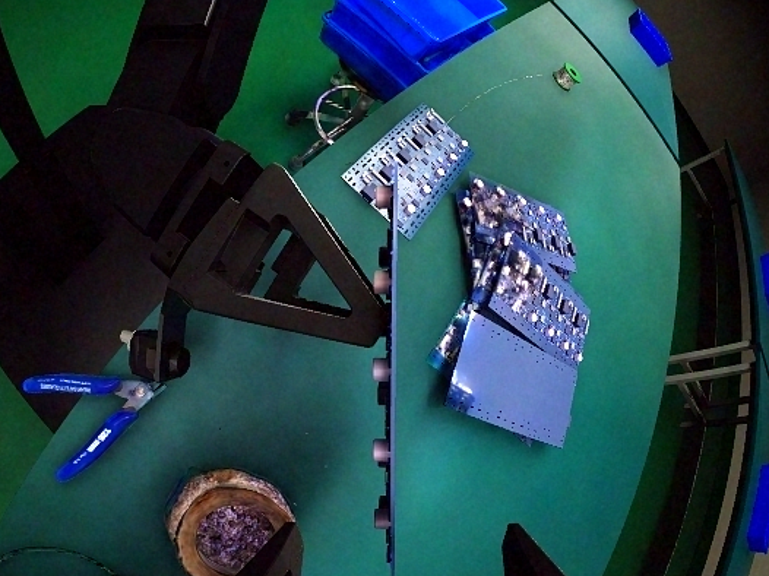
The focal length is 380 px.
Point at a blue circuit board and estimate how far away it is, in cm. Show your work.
Location: (432, 148)
Endpoints: (381, 138), (442, 195)
Span in the image = √((442 − 381)² + (195 − 138)²) = 83 px
Real span ≈ 10.3 cm
Depth = focal length × real span / span in the image = 380 × 10.3 / 83 = 47.2 cm
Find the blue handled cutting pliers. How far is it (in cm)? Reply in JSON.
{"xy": [116, 429], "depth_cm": 22.1}
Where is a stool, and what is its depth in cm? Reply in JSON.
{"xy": [367, 103], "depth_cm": 100.7}
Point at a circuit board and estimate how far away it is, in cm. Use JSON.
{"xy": [388, 456], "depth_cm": 15.2}
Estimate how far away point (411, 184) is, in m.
0.439
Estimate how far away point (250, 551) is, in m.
0.242
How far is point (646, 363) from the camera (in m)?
0.618
